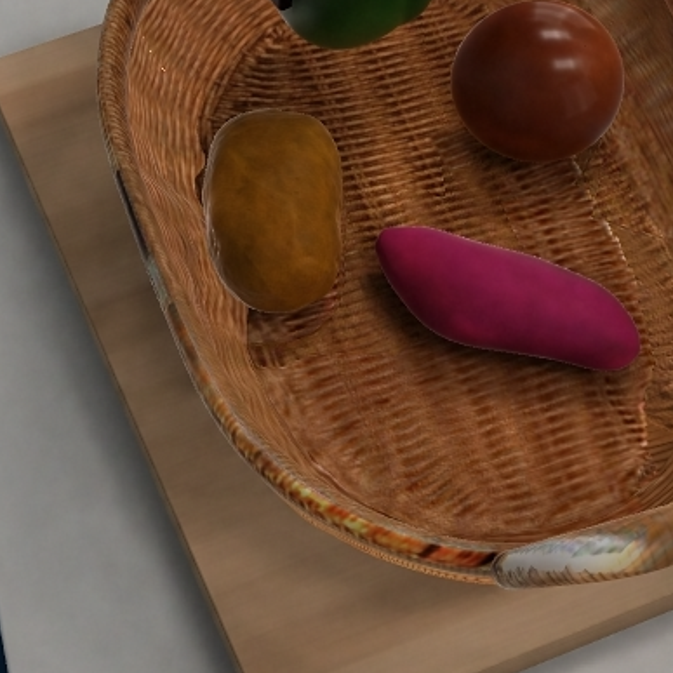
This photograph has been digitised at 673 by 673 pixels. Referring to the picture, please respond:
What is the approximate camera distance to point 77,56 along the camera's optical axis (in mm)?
1044

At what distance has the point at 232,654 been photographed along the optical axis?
0.903 metres

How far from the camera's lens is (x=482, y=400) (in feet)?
3.095

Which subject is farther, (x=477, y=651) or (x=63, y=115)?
(x=63, y=115)

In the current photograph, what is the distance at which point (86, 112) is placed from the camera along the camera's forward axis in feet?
3.372

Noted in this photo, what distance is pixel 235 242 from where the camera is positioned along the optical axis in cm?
92.7

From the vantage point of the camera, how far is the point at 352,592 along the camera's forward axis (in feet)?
2.985

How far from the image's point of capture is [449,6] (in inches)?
41.13

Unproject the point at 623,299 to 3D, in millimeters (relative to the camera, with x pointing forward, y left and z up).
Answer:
(967, -120, 15)

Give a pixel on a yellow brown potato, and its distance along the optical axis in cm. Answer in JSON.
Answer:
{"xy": [289, 261], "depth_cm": 92.6}

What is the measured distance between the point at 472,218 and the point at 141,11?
0.167m

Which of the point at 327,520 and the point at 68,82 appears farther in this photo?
the point at 68,82

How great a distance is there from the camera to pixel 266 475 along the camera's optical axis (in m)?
0.859

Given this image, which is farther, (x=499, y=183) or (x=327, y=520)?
(x=499, y=183)

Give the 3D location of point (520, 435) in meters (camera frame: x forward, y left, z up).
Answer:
(0.936, -0.075, -0.040)

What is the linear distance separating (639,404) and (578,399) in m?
0.026

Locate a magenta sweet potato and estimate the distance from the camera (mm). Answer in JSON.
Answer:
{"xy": [593, 326], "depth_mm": 928}

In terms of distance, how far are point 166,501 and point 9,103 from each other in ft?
0.691

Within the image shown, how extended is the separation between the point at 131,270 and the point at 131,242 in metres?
0.014
